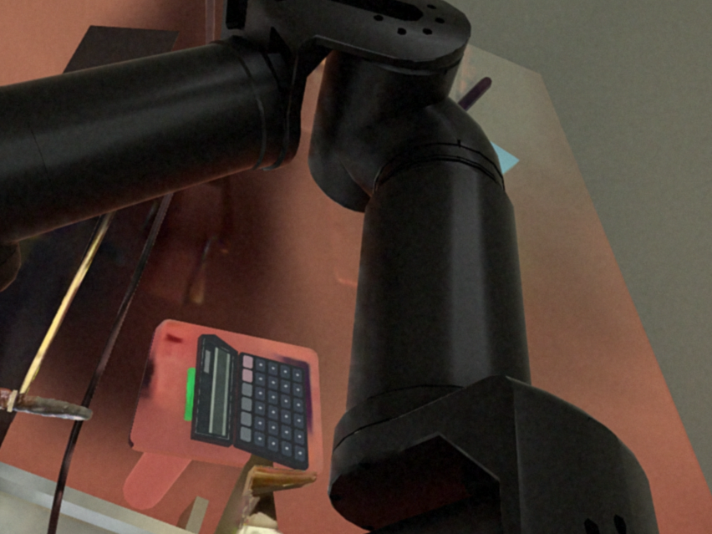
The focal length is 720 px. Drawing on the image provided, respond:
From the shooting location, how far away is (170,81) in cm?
38.1

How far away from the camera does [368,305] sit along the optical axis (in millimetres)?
336

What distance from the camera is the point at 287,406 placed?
1291 millimetres

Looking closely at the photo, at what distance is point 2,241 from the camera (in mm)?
357

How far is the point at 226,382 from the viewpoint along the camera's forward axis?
1259mm

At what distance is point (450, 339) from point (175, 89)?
0.199 meters

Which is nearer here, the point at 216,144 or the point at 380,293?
the point at 380,293

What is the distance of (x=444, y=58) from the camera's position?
1.274 feet

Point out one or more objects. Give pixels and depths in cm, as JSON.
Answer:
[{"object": "calculator", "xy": [223, 411], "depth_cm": 122.1}]

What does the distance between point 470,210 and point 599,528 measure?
173 millimetres

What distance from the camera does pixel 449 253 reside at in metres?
0.333

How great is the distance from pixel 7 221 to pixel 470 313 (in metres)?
0.221

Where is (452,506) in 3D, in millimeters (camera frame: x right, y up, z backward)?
(34, -84, -251)

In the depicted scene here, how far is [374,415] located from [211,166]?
18.8 centimetres

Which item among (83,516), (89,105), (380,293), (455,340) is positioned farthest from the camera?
(83,516)

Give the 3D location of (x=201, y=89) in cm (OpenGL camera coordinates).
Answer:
(-8.2, 9.5, -38.7)

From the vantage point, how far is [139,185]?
381 millimetres

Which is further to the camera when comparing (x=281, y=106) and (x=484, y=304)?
(x=281, y=106)
